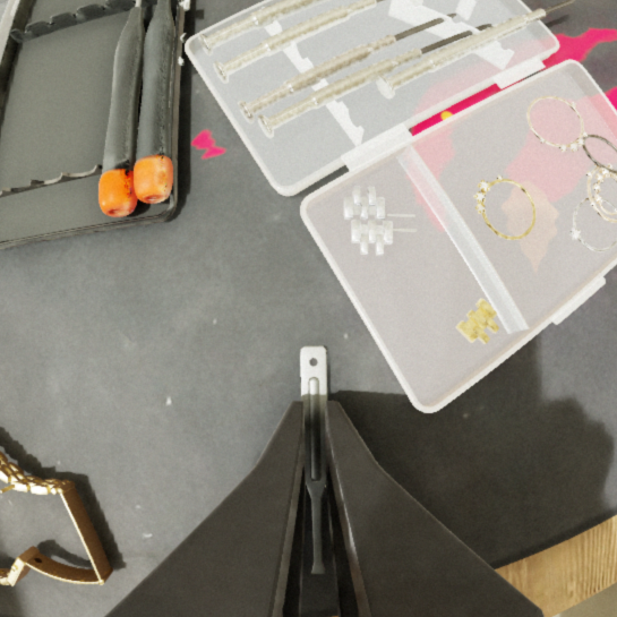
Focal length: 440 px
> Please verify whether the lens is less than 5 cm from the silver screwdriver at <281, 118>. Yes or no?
no
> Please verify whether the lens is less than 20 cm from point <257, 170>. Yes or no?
yes
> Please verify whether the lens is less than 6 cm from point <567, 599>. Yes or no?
no
